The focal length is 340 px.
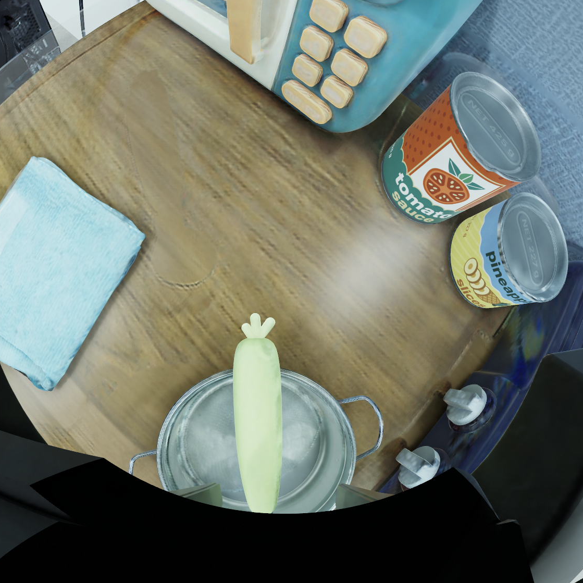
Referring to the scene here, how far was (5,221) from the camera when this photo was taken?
163 millimetres

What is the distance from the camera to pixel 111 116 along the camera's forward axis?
0.19 meters

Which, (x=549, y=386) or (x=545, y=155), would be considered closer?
(x=549, y=386)

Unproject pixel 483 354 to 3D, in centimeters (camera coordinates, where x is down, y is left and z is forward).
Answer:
(4.6, -13.7, 21.8)

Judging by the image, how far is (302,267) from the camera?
201 mm

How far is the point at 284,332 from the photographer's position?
0.20 m

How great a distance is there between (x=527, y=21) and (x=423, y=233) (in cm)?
16.1

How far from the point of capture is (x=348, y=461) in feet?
0.54

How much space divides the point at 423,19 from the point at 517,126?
9.3 cm

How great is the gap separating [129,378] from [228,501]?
93mm

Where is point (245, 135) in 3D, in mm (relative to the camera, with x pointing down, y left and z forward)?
(-100, 30, 204)

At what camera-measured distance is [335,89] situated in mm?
164

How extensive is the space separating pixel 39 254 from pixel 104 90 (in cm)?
12.5

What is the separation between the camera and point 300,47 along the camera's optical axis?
0.514 feet

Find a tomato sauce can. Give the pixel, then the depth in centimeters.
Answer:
[456, 140], 14.0 centimeters

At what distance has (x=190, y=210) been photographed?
0.19 metres

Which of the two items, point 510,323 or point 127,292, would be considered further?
point 510,323

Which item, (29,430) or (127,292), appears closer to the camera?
(29,430)

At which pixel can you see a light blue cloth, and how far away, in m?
(42, 263), 0.166 m
